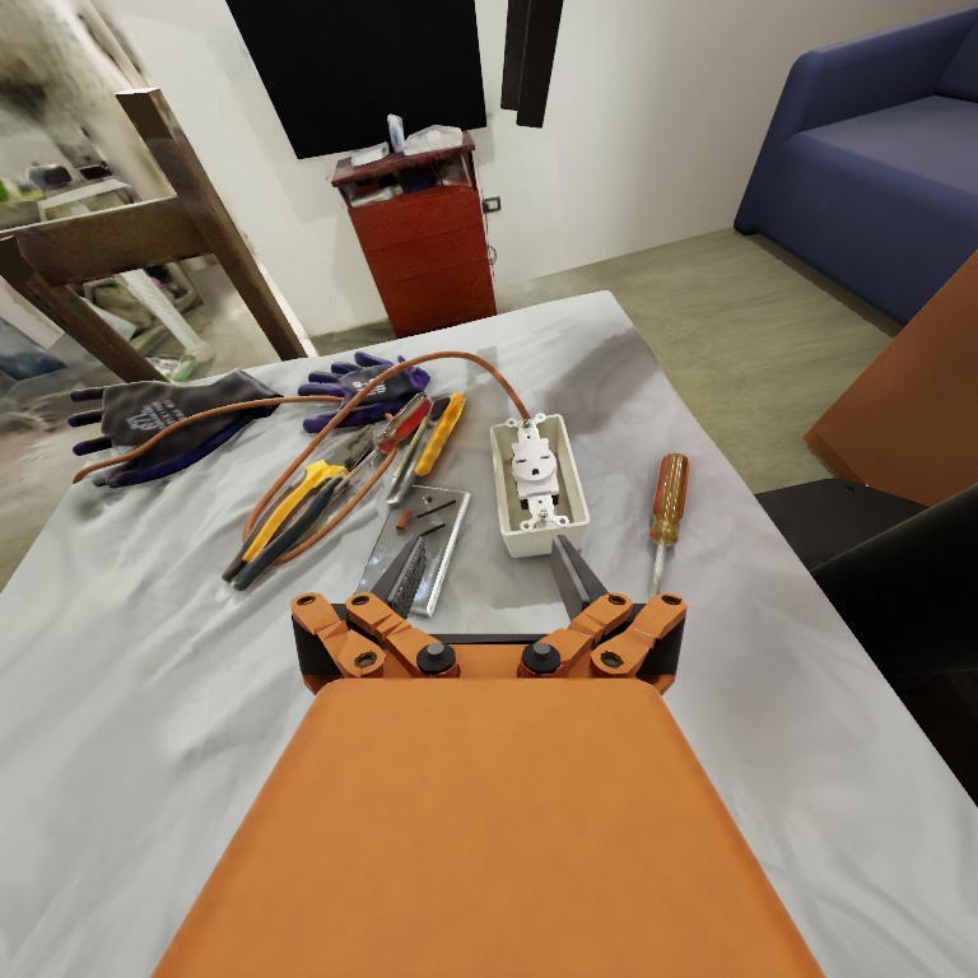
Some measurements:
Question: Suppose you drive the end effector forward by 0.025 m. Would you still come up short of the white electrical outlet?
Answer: Yes

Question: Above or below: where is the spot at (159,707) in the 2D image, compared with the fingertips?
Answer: Below

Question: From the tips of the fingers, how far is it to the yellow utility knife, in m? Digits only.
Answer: 0.149

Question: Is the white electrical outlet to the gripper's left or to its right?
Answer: right

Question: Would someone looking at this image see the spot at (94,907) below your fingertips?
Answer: Yes

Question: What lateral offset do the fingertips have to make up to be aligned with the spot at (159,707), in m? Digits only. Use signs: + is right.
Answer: -0.250

